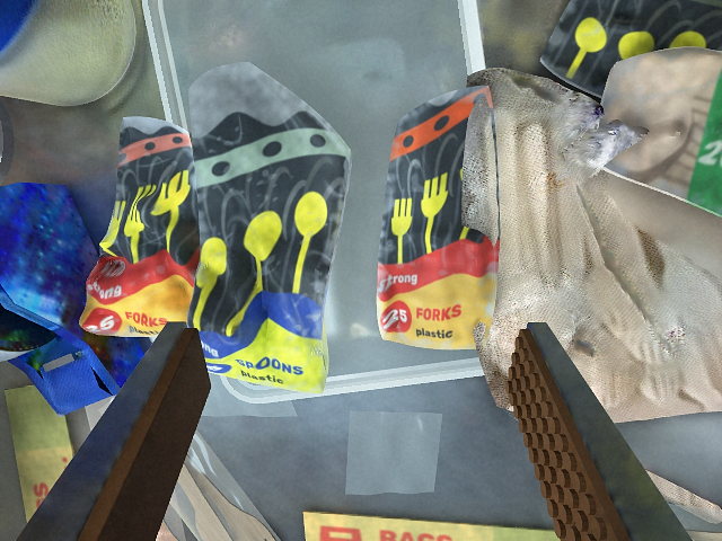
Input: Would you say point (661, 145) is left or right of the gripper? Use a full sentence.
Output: To line up with point (661, 145), the gripper must shift right.
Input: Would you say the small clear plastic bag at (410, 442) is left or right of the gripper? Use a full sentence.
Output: To line up with the small clear plastic bag at (410, 442), the gripper must shift right.
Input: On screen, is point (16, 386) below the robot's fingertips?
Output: Yes.
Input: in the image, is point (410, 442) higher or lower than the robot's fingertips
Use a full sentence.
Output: Point (410, 442) is lower in the image.
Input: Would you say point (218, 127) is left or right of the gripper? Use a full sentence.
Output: To line up with point (218, 127), the gripper must shift left.
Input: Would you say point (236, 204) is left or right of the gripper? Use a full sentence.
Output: To line up with point (236, 204), the gripper must shift left.
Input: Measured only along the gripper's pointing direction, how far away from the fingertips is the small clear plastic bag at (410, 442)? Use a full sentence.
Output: Counting only the direction the gripper points, the small clear plastic bag at (410, 442) is ahead of the jaw tips by 11.2cm.
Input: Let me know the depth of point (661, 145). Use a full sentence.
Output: The estimated depth of point (661, 145) from the camera is 25.2cm.
